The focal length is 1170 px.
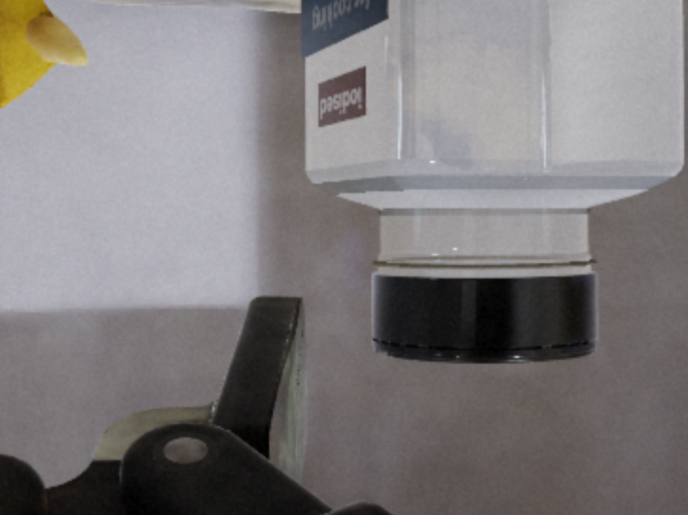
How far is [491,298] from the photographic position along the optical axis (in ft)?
0.854

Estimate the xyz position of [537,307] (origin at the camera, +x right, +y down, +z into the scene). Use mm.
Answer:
(44, 11, 262)

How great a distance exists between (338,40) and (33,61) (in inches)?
4.86

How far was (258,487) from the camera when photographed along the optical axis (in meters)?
0.105

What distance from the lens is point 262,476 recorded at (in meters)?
0.107

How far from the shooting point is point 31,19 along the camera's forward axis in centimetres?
34.7

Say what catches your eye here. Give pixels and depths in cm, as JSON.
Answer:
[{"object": "plastic bottle", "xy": [448, 99], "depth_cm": 24.4}]

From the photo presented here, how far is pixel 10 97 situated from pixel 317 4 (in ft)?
0.405

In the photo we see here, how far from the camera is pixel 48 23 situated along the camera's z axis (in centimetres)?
34.2

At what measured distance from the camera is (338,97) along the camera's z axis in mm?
276

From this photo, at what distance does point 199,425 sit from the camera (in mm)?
115

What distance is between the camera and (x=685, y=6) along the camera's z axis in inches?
10.48

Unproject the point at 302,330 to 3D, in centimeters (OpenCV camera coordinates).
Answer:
(-0.5, 0.9, 15.2)
